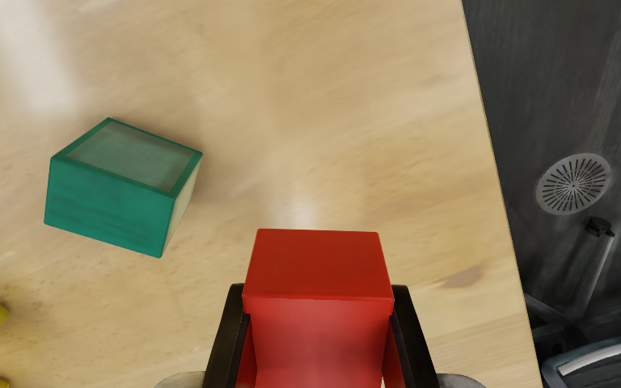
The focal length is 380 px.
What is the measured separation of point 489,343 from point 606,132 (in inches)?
46.22

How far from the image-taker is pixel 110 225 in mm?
127

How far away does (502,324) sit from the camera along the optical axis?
0.21 metres

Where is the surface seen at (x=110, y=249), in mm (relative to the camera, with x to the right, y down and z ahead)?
(-96, 26, 180)

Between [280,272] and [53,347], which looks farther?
[53,347]

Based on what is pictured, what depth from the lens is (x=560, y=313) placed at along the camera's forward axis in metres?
1.26

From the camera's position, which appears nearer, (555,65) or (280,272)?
(280,272)

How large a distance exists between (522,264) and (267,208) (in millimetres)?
1410

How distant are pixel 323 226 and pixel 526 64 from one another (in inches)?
41.24

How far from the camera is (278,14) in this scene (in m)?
0.13

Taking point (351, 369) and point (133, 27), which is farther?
point (133, 27)

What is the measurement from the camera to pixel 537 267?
1.33 m

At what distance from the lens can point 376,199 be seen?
166 millimetres

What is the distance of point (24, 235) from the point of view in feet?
0.58

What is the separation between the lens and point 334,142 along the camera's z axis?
6.02 inches

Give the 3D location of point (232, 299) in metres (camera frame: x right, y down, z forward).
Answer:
(-0.020, 0.027, 0.098)

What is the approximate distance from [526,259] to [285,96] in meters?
1.42

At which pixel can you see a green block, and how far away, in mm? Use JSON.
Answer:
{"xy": [143, 191], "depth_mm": 120}
